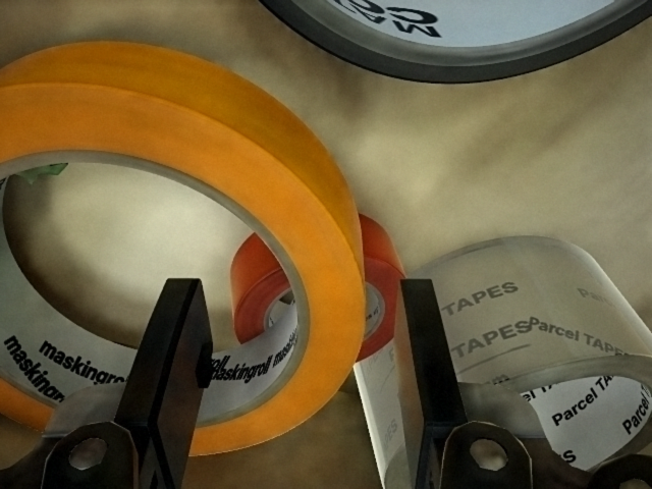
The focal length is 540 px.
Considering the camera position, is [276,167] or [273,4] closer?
[273,4]

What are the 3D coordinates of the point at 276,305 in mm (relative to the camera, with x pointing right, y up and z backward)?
(-16, -20, -174)

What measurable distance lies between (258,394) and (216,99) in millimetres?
73

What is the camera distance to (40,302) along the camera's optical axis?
0.147 meters

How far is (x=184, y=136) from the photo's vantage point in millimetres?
94

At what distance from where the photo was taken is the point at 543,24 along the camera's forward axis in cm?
8.1

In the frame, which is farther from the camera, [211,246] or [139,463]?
[211,246]

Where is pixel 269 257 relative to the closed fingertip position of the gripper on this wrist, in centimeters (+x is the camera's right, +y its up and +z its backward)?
(-1.1, 1.1, -2.4)

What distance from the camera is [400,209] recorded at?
0.530 ft

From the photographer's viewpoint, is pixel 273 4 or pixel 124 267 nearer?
pixel 273 4

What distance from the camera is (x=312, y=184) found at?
10.2cm

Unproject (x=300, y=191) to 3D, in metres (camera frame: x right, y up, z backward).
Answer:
(-0.005, 0.010, -0.100)

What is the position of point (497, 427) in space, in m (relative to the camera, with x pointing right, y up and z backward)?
(0.025, -0.027, -0.079)

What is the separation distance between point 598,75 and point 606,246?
0.231 feet

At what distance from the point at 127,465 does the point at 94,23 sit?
88 mm

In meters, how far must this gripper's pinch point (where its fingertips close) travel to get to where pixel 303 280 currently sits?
0.011

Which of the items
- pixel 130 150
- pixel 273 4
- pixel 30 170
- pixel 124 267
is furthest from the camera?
pixel 124 267

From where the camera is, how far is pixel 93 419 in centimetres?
8.7

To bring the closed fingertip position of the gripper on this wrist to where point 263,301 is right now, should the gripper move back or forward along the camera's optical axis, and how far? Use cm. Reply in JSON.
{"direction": "forward", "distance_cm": 2.7}

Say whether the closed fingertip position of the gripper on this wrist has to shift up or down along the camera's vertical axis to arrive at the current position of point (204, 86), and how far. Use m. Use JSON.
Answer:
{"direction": "up", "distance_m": 0.044}

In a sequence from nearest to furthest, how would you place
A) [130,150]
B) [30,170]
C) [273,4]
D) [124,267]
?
1. [273,4]
2. [130,150]
3. [30,170]
4. [124,267]

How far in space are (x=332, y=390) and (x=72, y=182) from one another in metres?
0.083

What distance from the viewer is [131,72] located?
9.6 cm

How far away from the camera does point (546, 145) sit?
155 millimetres

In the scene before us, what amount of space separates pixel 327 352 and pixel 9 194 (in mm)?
89

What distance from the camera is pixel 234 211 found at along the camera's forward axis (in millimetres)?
103

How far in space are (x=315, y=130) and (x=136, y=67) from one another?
0.052 meters
